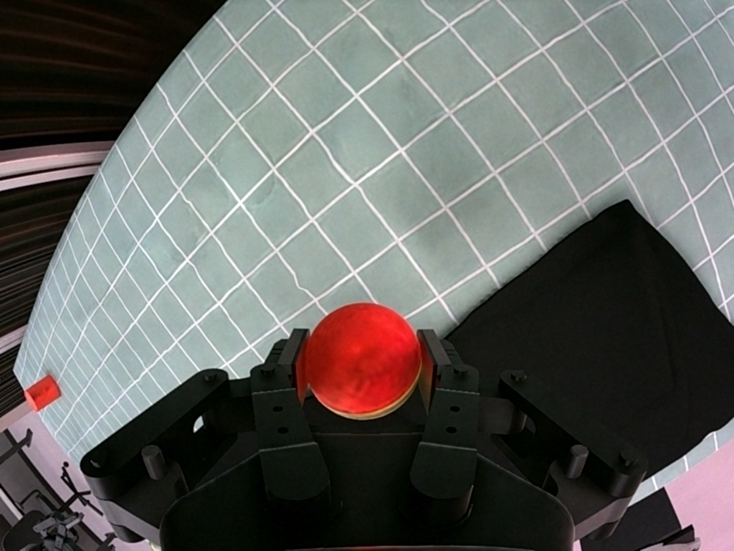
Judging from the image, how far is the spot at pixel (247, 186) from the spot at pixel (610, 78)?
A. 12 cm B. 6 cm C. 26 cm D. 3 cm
C. 26 cm
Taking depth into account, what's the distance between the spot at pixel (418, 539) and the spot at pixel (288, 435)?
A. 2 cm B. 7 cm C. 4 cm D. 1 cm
C. 4 cm
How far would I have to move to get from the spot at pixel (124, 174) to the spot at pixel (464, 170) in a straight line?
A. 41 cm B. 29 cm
B. 29 cm
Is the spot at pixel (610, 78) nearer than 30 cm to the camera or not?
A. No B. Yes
B. Yes
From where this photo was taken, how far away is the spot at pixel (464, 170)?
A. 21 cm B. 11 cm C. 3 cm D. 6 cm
A. 21 cm
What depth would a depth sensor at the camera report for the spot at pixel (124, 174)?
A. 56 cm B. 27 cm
B. 27 cm
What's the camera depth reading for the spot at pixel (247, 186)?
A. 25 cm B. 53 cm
A. 25 cm
